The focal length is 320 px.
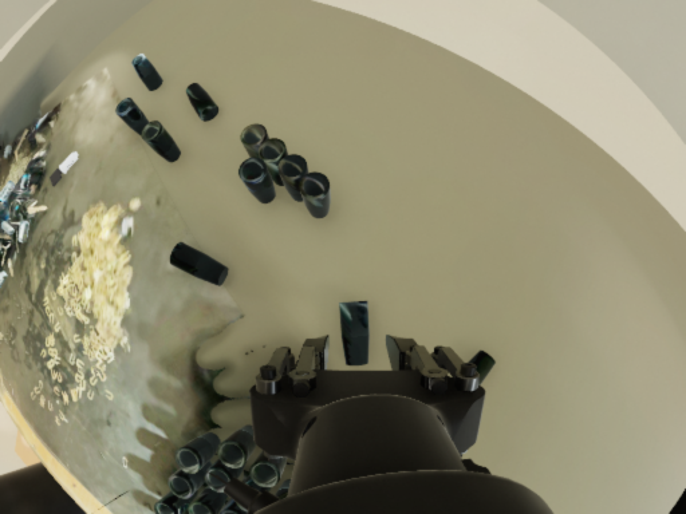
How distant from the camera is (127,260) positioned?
28.4 centimetres

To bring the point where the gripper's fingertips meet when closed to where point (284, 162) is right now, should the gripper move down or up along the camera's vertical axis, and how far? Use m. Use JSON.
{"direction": "up", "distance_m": 0.137}

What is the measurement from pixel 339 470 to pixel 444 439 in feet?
0.098

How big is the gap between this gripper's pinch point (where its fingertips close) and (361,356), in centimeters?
2.8

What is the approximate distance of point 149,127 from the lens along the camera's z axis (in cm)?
26.5

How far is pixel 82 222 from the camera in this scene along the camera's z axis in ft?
0.967

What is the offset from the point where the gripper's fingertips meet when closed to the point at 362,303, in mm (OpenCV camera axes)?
(5, -23, 26)

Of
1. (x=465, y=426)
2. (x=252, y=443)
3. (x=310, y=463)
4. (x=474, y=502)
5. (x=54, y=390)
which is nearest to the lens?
(x=474, y=502)

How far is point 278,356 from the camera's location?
137mm

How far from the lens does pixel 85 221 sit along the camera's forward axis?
0.955 ft

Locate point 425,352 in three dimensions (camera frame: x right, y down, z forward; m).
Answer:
(0.038, 0.045, 0.143)

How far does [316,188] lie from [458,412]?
215 mm

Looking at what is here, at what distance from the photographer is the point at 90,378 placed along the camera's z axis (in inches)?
10.13

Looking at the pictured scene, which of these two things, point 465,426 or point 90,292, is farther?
point 90,292

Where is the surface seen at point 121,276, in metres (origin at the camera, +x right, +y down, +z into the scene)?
(-0.227, 0.020, 0.278)

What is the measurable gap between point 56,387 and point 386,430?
409 millimetres

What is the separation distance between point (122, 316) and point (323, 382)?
26.2 centimetres

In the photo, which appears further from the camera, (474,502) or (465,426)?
(465,426)

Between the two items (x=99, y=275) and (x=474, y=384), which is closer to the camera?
(x=474, y=384)

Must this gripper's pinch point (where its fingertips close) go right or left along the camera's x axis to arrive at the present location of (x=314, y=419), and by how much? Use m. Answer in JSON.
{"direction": "left", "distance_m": 0.019}

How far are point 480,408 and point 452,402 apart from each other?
1.5 cm

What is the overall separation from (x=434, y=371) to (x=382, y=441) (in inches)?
2.43

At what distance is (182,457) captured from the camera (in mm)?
207

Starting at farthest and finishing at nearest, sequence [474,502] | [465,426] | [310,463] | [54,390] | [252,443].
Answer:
[54,390] > [252,443] > [465,426] > [310,463] > [474,502]

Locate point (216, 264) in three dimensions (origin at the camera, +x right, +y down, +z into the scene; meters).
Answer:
(-0.111, 0.006, 0.269)

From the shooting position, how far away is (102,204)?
0.299 m

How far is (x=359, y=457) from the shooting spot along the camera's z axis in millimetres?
59
